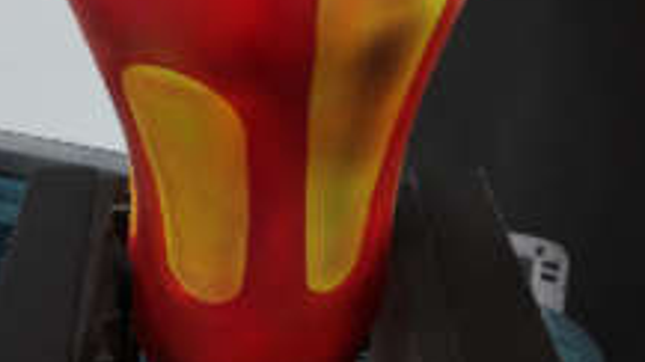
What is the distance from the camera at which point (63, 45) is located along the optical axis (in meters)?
1.963

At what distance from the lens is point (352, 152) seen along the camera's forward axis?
0.102 meters

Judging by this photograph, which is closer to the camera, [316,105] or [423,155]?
[316,105]

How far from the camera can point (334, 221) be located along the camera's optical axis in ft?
0.349

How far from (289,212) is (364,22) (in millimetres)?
19

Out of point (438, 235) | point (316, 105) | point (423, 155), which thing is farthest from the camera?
point (423, 155)

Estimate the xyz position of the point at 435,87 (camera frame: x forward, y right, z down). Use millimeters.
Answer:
(547, 45, -38)

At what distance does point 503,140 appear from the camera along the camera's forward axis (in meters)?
0.492

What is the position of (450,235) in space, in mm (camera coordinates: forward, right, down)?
(119, 11, 5)

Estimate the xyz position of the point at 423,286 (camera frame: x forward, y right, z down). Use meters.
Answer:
(0.114, 0.008, 0.009)

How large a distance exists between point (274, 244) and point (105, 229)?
0.064 feet

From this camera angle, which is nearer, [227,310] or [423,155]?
[227,310]

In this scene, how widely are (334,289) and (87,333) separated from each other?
0.021 metres

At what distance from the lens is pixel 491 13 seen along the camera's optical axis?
0.483 metres

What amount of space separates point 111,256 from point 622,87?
31.1cm

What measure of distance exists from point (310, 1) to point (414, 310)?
0.033 meters

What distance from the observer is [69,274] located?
4.38 inches

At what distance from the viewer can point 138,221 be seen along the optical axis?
0.111 m

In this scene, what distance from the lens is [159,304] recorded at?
11.4 cm

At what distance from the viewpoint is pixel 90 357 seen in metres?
0.103

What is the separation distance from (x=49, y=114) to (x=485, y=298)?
1769 mm

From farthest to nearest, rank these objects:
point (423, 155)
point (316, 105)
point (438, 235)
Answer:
point (423, 155)
point (438, 235)
point (316, 105)
